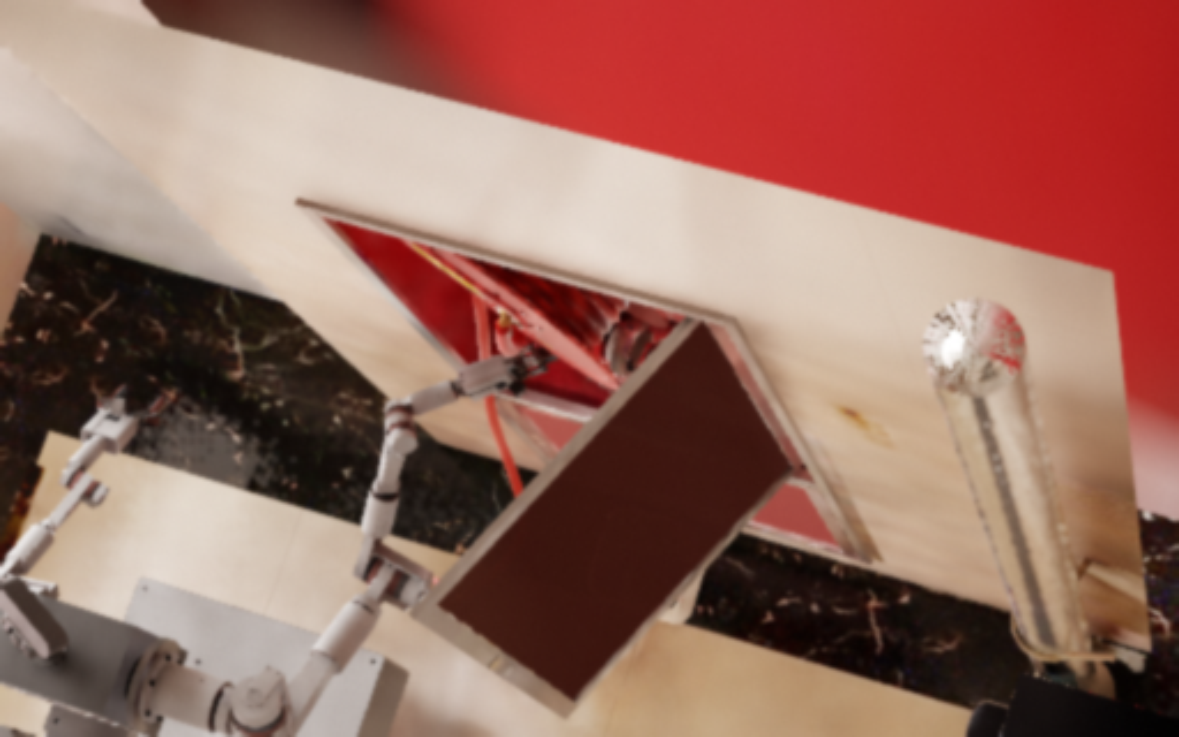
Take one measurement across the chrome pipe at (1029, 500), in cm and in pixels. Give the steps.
Actual size ≈ 11.6 cm
Opposite edges: (979, 515), (1059, 492)
Apparent size = sqrt((1059 - 979)^2 + (515 - 492)^2) = 83 px
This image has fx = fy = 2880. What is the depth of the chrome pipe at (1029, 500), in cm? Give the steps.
Depth = focal length * actual size / apparent size = 2880 * 11.6 / 83 = 402.5 cm
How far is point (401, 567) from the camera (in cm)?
510.8
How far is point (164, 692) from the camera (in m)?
4.91
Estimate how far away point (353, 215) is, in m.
4.28
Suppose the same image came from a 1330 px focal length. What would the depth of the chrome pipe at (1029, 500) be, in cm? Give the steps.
Depth = focal length * actual size / apparent size = 1330 * 11.6 / 83 = 185.9 cm
